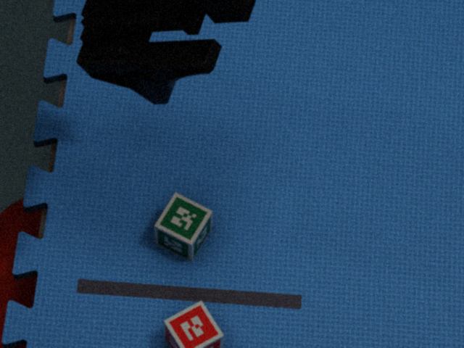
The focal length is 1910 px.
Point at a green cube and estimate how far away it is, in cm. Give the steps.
Location: (178, 218)
Edges: (170, 251), (195, 202)
Apparent size = √((195 − 170)² + (251 − 202)²) = 55 px
Actual size ≈ 4.4 cm
Distance = focal length × actual size ÷ apparent size = 1910 × 4.4 ÷ 55 = 152.8 cm
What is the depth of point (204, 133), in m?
1.521
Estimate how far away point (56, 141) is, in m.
1.517
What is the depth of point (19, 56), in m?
2.106
